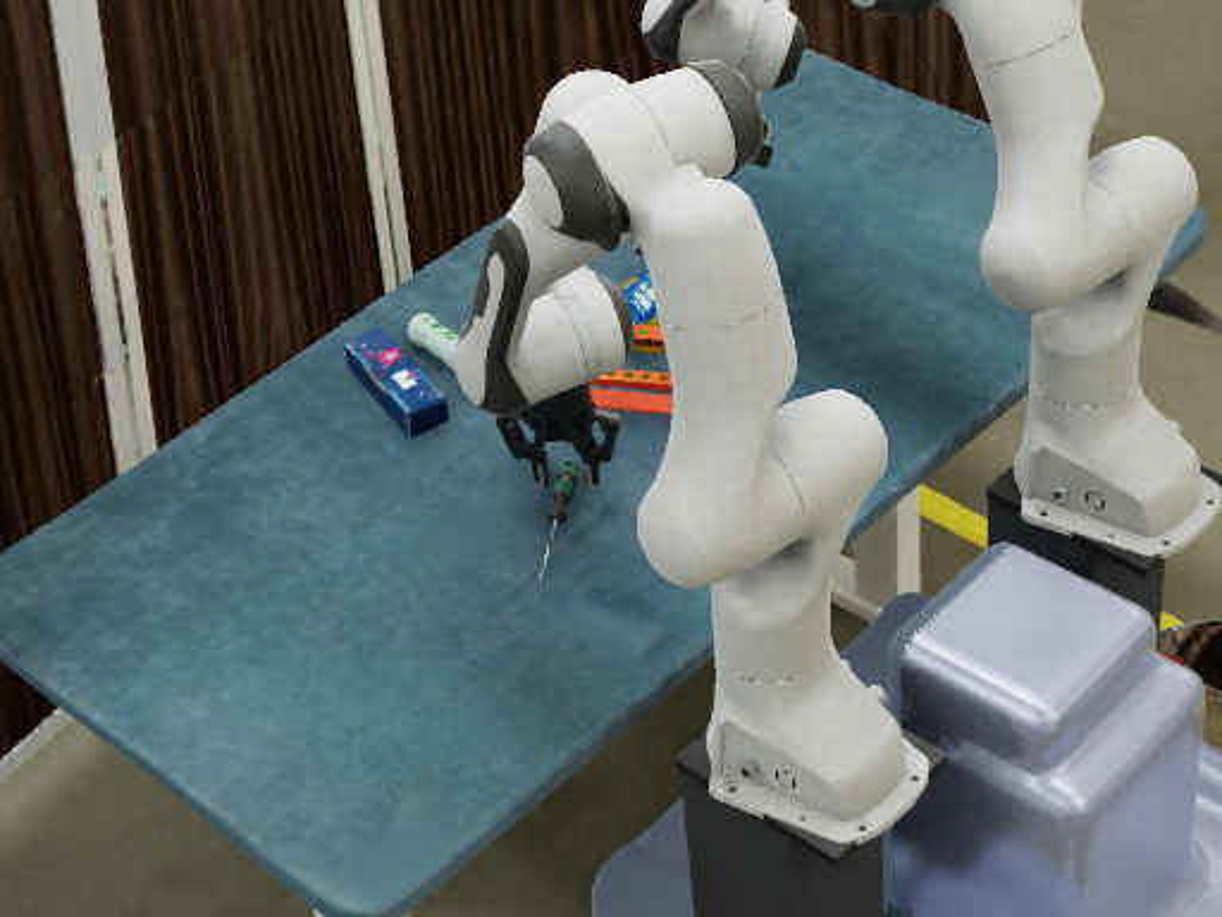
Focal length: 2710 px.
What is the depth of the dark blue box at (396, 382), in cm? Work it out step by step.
Real size ≈ 6.0 cm
Edges: (377, 399), (417, 366)
Size in pixels = sqrt((417 - 377)^2 + (399 - 366)^2) = 52 px
Depth = focal length * real size / size in pixels = 2710 * 6.0 / 52 = 312.7 cm
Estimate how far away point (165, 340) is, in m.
3.512
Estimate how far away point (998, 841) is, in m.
2.731
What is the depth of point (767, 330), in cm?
231.5
